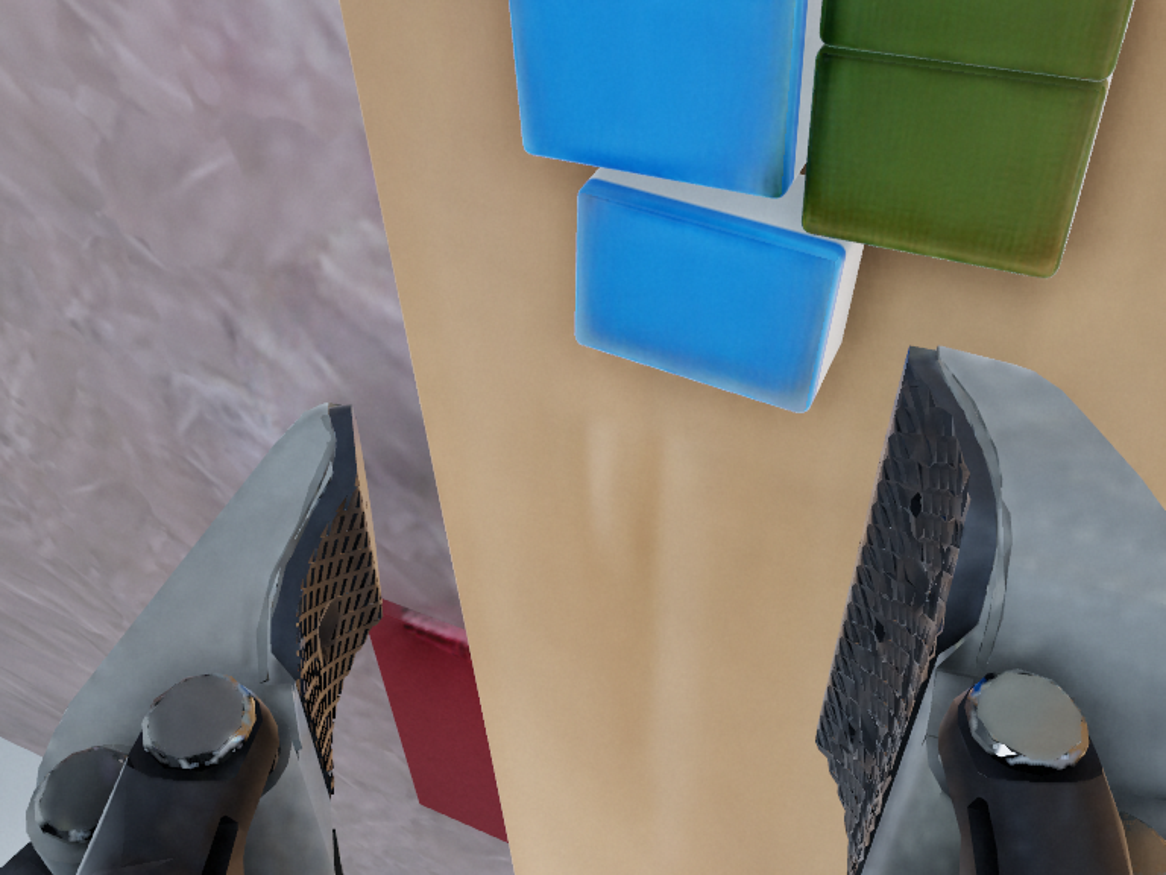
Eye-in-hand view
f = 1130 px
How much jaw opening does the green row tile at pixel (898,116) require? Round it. Around 4 cm.
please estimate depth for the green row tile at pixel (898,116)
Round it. Around 15 cm.
